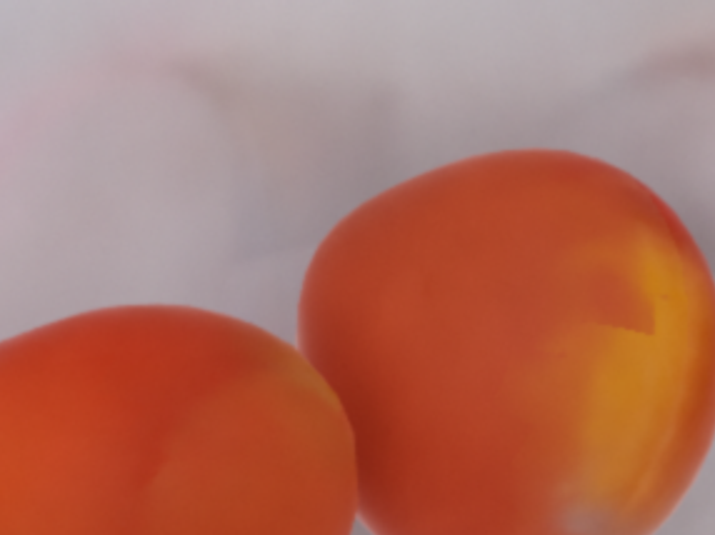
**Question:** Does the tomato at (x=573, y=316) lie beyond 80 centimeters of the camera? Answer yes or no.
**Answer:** No.

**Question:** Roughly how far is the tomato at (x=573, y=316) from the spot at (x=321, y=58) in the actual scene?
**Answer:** 6.2 centimeters.

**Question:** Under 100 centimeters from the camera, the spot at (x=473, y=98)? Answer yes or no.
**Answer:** Yes.

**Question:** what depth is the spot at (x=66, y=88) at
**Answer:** 44.3 centimeters.

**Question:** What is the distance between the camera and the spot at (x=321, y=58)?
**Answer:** 45.8 centimeters.

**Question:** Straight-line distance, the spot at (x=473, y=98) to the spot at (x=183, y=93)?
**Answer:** 4.0 centimeters.

